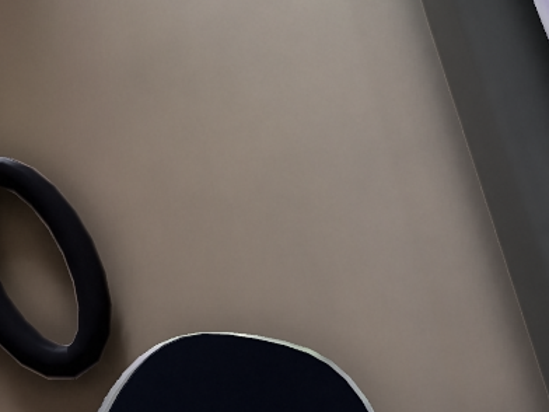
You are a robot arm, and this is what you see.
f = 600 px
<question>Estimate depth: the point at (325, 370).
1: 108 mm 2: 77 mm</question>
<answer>1: 108 mm</answer>
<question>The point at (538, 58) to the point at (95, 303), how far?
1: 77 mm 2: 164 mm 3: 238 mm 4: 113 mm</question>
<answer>4: 113 mm</answer>
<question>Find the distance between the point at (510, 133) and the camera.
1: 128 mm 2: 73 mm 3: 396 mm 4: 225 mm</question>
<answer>1: 128 mm</answer>
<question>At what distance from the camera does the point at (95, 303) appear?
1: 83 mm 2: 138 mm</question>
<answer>2: 138 mm</answer>
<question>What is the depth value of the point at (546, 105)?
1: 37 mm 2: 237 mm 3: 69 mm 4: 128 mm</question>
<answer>4: 128 mm</answer>
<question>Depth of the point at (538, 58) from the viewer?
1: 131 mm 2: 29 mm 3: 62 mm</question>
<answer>1: 131 mm</answer>
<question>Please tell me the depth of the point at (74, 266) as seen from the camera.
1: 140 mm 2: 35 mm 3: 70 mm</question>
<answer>1: 140 mm</answer>
